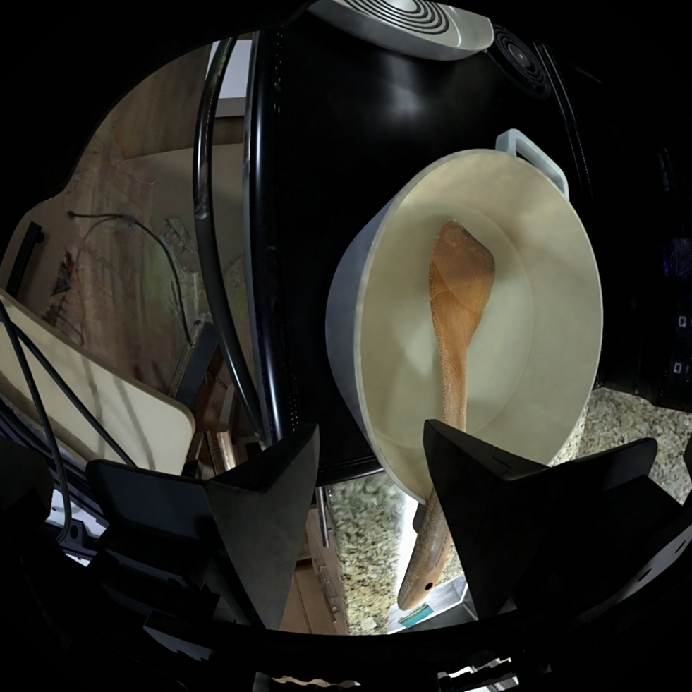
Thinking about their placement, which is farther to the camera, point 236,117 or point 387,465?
point 236,117

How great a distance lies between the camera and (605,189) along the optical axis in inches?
13.46

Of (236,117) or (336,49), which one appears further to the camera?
(236,117)

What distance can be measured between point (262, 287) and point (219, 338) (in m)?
0.09

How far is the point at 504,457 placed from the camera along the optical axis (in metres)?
0.06

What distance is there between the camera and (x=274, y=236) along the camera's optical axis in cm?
21.6

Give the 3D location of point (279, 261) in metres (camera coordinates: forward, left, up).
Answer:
(0.223, 0.052, 0.067)

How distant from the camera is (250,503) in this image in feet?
0.15

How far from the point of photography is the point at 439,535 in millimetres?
132

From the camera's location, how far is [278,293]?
224mm

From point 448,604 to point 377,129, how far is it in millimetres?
1299

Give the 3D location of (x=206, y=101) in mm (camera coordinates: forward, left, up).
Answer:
(227, 158, 277)

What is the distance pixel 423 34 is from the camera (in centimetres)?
21.3

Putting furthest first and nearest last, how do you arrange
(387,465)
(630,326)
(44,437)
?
(630,326), (44,437), (387,465)

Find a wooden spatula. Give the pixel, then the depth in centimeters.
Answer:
[458,319], 22.7 centimeters

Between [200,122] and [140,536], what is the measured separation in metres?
0.36

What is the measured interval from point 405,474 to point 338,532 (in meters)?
0.25

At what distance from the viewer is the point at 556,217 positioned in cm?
18.6
